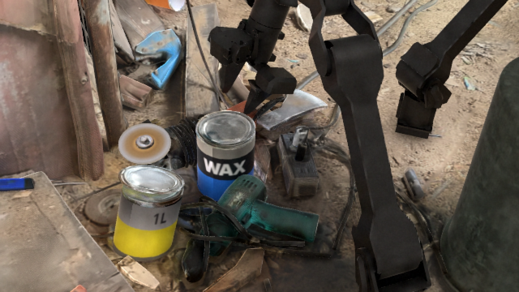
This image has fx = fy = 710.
### Work out how far the brown wood offcut at x=232, y=281 is from the camera's viewpoint.
102.5 centimetres

### Measure how far the dark rectangular block at x=302, y=182 and the green power drill at x=292, y=224 are from each other.
10.3 centimetres

### For my lab report, what is the width of the dark rectangular block at x=302, y=182?
5.5 centimetres

